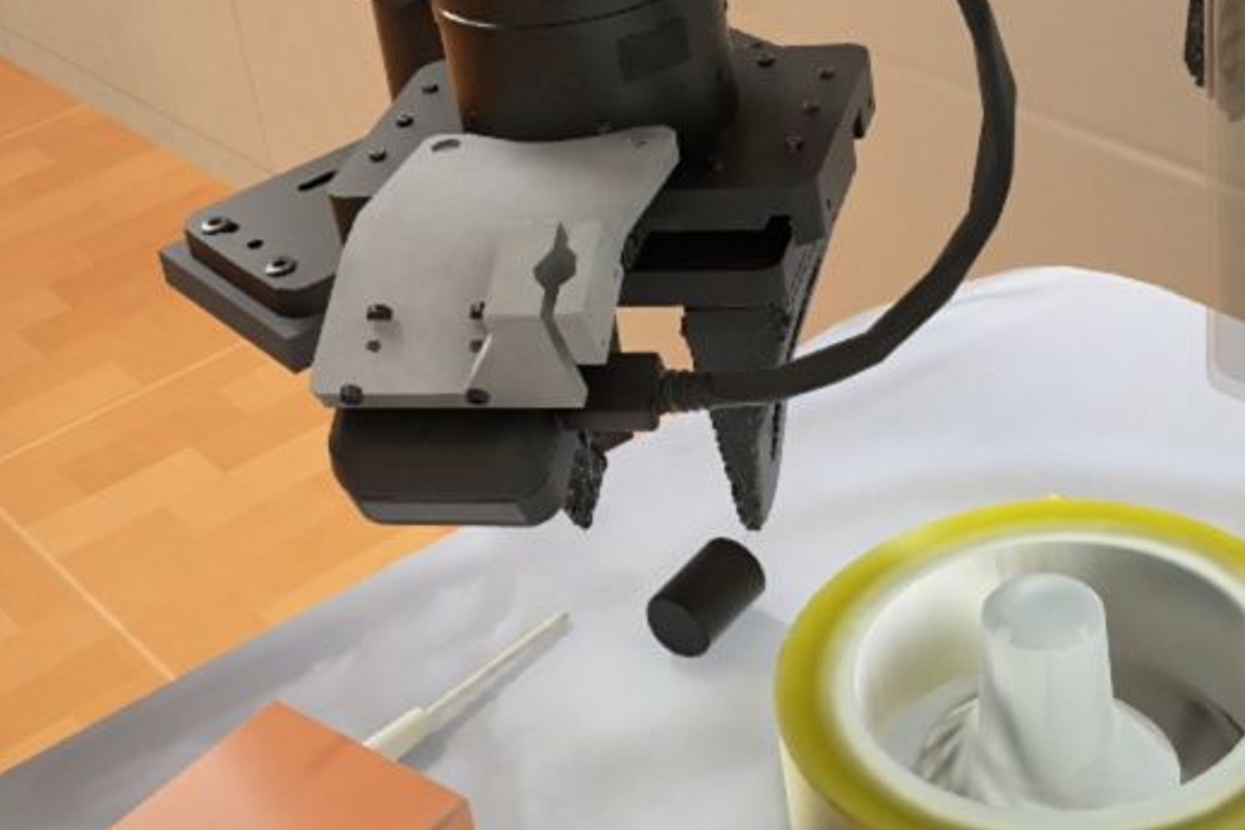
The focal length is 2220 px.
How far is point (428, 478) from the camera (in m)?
0.396
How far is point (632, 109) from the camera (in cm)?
42.6
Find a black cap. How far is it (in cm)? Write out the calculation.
Position in the image: (704, 617)
Opposite edges: (661, 642), (750, 553)
Size in pixels = √((750 − 661)² + (642 − 553)²) = 126 px
Real size ≈ 3.0 cm
Distance from the camera = focal length × real size ÷ size in pixels = 2220 × 3.0 ÷ 126 = 52.9 cm
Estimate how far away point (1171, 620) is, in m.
0.481
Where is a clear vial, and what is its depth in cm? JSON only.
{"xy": [1243, 173], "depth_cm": 28.6}
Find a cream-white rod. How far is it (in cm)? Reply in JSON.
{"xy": [397, 737], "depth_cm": 49.9}
